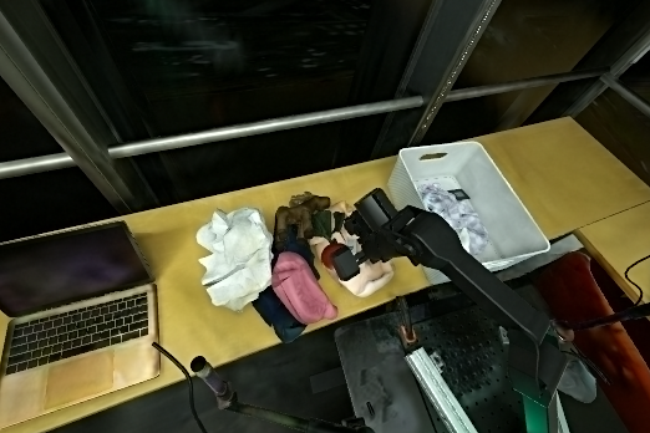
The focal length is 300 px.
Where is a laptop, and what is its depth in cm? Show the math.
Location: (98, 355)
Edge pixels: (39, 235), (84, 401)
Apparent size = √((84 - 39)² + (401 - 235)²) = 172 px
Physical size ≈ 35.1 cm
Distance = focal length · physical size / apparent size = 300 · 35.1 / 172 = 61.2 cm
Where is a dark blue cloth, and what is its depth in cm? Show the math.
Location: (269, 307)
Edge pixels: (259, 294), (297, 336)
Apparent size = √((297 - 259)² + (336 - 294)²) = 57 px
Physical size ≈ 13.3 cm
Distance = focal length · physical size / apparent size = 300 · 13.3 / 57 = 70.0 cm
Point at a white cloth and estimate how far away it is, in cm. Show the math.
Location: (238, 258)
Edge pixels: (232, 211), (238, 312)
Apparent size = √((238 - 232)² + (312 - 211)²) = 101 px
Physical size ≈ 25.3 cm
Distance = focal length · physical size / apparent size = 300 · 25.3 / 101 = 75.1 cm
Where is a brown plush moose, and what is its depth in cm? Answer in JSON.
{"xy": [300, 210], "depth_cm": 84.5}
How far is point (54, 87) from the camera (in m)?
0.552
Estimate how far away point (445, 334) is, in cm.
74.9
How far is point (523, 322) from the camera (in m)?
0.407
